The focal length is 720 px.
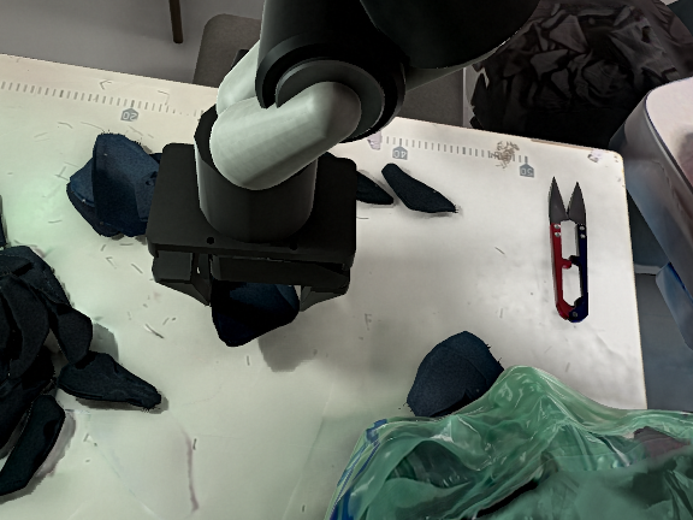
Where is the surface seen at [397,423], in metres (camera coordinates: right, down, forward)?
(0.029, 0.093, 0.413)

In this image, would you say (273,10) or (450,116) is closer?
(273,10)

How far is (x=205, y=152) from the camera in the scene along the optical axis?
32.4 centimetres

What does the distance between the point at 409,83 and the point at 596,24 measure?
724 mm

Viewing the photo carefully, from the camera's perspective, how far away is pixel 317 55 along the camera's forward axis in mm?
262

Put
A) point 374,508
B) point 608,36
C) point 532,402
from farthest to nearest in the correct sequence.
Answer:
point 608,36 → point 532,402 → point 374,508

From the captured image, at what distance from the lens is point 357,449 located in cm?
42.8

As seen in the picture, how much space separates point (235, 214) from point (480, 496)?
7.76 inches

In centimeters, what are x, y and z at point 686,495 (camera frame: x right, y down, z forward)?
(18.8, 13.0, 39.2)

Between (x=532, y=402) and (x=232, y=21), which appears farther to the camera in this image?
(x=232, y=21)

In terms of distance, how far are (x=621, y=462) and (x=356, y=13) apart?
285mm

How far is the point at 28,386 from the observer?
1.417ft

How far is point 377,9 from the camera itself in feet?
0.81

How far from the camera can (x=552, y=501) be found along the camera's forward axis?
0.38 m

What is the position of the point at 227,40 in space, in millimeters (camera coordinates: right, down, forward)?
(-202, -375, 1244)

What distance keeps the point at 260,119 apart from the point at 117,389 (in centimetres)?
22.4

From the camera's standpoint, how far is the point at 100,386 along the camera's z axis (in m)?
0.43

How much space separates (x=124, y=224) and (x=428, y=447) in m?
0.24

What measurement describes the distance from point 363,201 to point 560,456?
0.735 feet

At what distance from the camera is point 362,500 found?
385 millimetres

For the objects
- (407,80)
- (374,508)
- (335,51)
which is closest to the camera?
(335,51)

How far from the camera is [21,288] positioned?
44.3 centimetres
